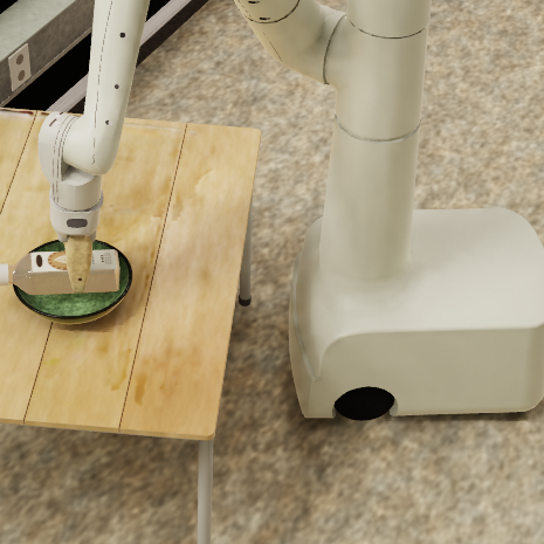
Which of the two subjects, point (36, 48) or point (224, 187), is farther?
point (36, 48)

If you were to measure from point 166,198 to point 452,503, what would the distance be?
800 mm

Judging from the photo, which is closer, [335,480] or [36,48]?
[335,480]

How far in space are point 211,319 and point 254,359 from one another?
1.871 feet

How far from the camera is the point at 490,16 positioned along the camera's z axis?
3.980 metres

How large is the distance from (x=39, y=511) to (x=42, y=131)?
823 millimetres

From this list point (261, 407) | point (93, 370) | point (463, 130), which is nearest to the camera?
point (93, 370)

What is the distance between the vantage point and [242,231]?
2580 millimetres

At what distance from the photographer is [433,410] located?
9.216 ft

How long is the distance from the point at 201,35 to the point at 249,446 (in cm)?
146.3

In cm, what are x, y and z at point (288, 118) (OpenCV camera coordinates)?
(4.2, -39.2, 359.0)

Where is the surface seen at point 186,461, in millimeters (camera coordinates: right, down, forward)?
(-167, 370, 2760)

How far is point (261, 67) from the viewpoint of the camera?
3755 mm

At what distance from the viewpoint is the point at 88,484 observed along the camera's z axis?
2.711 meters

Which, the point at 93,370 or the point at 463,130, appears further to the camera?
the point at 463,130

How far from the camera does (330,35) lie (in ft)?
7.876

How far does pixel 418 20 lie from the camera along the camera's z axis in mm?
2312

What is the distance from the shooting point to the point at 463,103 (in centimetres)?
366.6

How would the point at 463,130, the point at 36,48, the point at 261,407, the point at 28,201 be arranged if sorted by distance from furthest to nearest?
the point at 463,130 > the point at 36,48 > the point at 261,407 > the point at 28,201

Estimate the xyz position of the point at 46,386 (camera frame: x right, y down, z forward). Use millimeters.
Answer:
(-364, 185, 2285)

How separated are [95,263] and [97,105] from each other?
32.0 cm

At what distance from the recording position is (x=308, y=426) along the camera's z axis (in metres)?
2.836

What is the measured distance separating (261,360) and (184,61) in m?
1.116
